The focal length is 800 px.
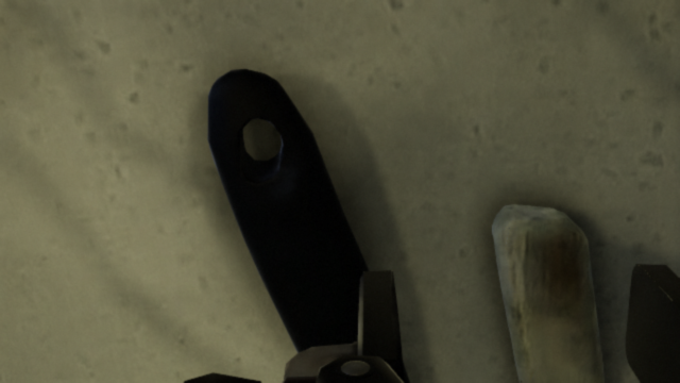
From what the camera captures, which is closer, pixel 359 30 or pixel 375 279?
pixel 375 279

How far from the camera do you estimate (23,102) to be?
219 millimetres

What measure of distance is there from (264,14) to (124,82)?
0.139ft

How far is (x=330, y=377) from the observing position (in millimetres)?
117

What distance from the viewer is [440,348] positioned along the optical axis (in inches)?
9.53

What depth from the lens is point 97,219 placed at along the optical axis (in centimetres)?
23.0

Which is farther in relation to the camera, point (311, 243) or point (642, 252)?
point (642, 252)

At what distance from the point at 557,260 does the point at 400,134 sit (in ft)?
0.18

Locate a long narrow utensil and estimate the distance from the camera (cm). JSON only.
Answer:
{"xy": [567, 311], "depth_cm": 22.5}

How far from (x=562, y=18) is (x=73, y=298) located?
160 millimetres

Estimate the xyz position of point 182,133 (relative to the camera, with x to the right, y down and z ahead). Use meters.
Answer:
(-0.044, -0.016, 0.222)

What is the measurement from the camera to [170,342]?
9.51 inches

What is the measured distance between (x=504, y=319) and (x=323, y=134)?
0.08m

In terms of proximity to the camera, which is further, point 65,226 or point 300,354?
point 65,226

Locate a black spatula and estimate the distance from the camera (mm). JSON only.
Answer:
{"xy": [272, 212], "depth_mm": 202}

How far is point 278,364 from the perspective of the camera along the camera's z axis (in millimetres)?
244

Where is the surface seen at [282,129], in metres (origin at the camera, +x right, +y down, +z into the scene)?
(-0.014, -0.015, 0.198)

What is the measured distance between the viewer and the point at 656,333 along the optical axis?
0.15 m

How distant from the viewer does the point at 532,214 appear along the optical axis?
0.22 meters
